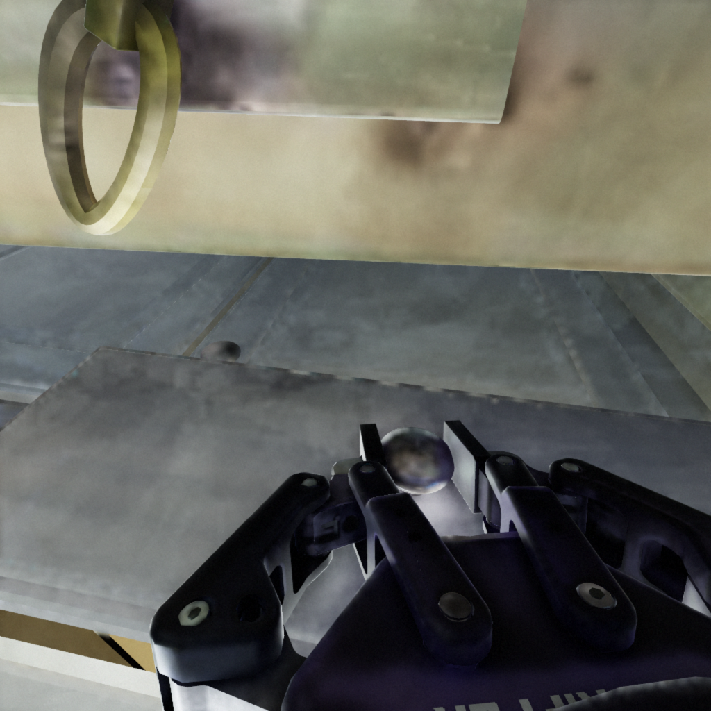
| camera range to the surface at x=37, y=119 | 110 mm |
| depth to the surface at x=226, y=425 | 189 mm |
| lens-to-surface at x=350, y=632 distance | 69 mm |
| the surface at x=502, y=675 camera depth | 61 mm |
| the surface at x=539, y=322 to the surface at x=350, y=632 dist | 400 mm |
| range to the surface at x=216, y=578 | 79 mm |
